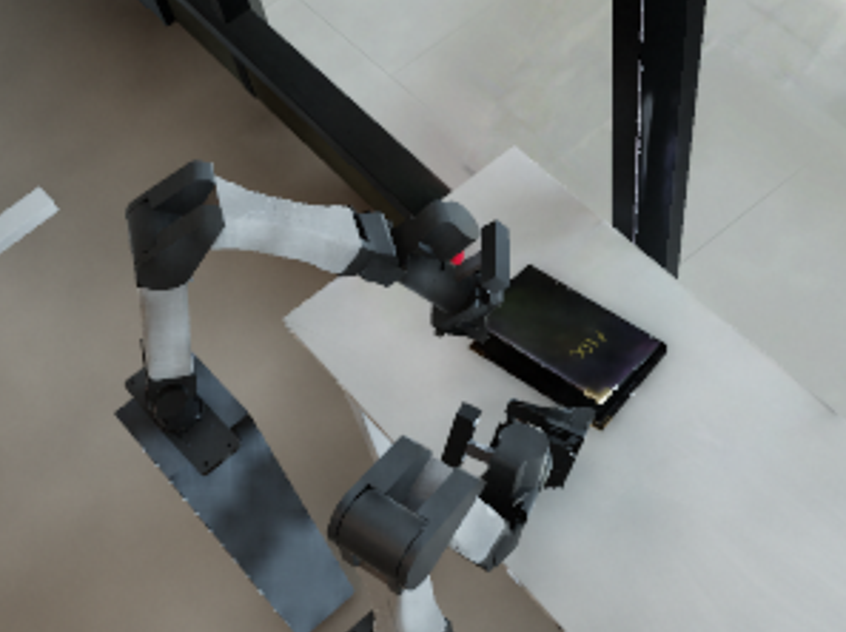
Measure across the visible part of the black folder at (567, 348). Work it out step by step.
True size ≈ 15.1 cm
Opposite edges: (539, 392), (597, 302)
Apparent size = √((597 - 539)² + (392 - 302)²) = 107 px
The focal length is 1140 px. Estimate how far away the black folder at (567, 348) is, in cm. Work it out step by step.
Distance from the camera = focal length · true size / apparent size = 1140 · 15.1 / 107 = 160.9 cm
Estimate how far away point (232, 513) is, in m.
1.703
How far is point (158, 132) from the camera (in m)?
2.910
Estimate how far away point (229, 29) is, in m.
2.680
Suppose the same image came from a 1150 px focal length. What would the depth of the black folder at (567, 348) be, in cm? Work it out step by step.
Distance from the camera = focal length · true size / apparent size = 1150 · 15.1 / 107 = 162.3 cm
